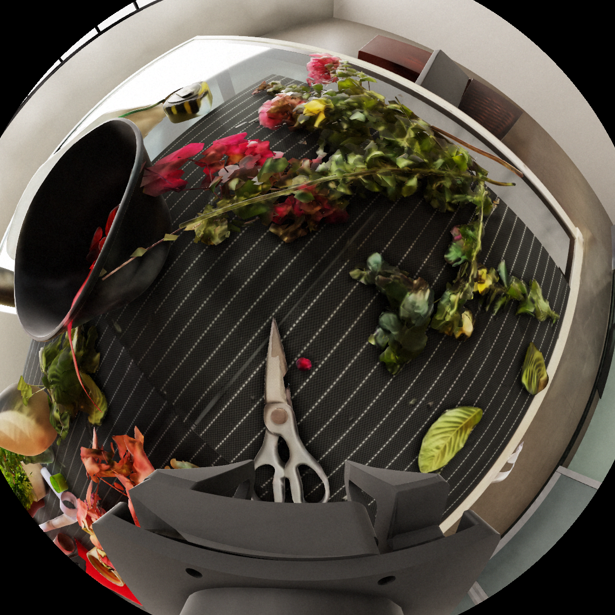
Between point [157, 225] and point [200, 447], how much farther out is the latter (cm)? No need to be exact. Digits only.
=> 3
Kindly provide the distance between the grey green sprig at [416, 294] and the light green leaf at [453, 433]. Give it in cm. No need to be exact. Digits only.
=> 15
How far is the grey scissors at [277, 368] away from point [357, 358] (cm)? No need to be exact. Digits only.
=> 7
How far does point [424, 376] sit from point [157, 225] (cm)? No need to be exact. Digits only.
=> 27
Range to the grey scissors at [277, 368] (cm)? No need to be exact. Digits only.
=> 20
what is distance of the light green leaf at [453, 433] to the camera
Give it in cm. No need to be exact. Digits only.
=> 19
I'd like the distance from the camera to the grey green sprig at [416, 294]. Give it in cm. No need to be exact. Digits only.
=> 17
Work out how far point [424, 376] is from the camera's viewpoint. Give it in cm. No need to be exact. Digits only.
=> 20
